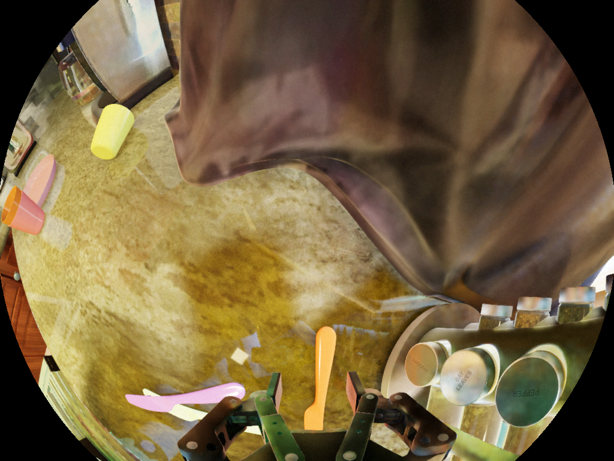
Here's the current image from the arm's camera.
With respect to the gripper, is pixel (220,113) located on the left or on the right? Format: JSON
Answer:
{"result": "left"}
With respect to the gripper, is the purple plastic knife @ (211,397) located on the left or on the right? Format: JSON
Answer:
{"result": "left"}
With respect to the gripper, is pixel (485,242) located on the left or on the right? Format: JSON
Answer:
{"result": "right"}
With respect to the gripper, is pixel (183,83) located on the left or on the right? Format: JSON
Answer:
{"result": "left"}
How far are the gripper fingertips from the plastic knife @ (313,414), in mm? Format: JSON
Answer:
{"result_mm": 83}
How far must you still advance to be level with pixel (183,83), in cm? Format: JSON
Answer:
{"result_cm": 2}
